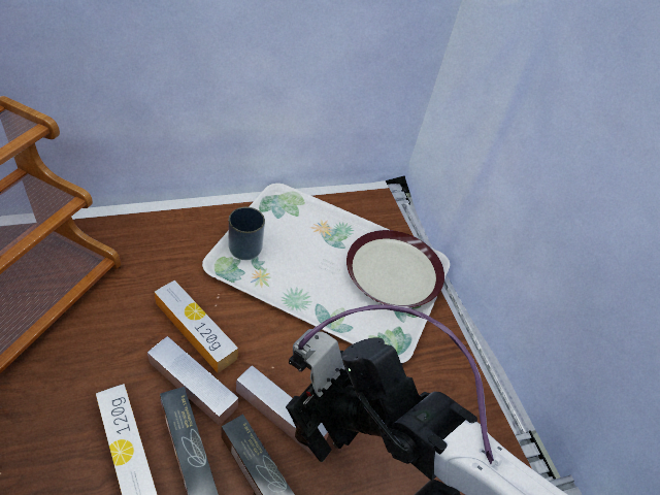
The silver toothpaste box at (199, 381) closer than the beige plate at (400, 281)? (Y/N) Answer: Y
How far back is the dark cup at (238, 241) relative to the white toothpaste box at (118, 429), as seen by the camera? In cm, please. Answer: 24.7 centimeters
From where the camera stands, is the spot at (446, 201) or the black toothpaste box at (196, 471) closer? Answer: The black toothpaste box at (196, 471)
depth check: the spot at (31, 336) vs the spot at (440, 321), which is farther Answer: The spot at (440, 321)
